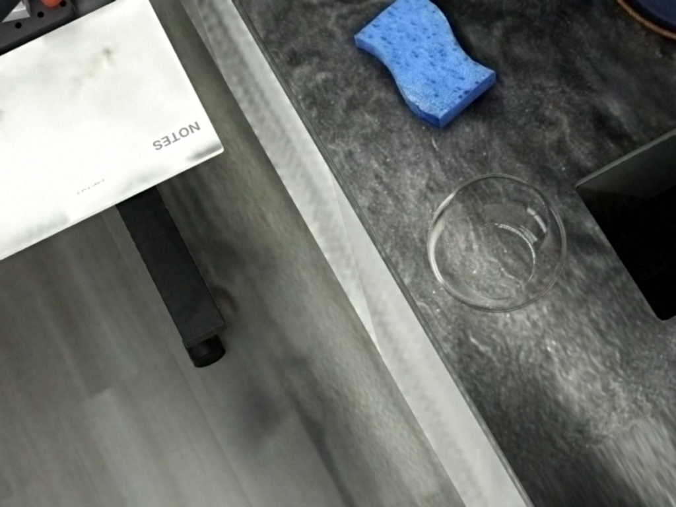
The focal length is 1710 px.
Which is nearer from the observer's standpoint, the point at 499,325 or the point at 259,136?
the point at 499,325

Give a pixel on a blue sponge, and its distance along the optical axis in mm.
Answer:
(421,77), 1538 mm

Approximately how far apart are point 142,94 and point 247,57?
0.639 ft

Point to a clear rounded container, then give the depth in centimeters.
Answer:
(509,247), 149.8 centimeters

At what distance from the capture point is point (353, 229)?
172.4 centimetres

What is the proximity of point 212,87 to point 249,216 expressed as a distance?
21.7 cm

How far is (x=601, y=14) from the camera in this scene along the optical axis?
156.9 cm

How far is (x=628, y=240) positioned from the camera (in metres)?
2.080

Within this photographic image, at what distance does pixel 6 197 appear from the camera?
1.697 meters

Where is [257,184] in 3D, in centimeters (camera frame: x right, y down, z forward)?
(-11.8, -10.1, 249.7)

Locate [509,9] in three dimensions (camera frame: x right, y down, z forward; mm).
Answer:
(158, -225, 1580)

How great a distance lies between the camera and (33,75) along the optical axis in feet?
5.710

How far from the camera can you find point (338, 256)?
6.852 ft

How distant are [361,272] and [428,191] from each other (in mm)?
380

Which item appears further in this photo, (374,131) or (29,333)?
(29,333)

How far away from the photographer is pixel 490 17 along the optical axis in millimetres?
1580

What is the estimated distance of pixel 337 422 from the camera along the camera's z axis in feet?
7.755

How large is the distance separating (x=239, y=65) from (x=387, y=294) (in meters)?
0.440
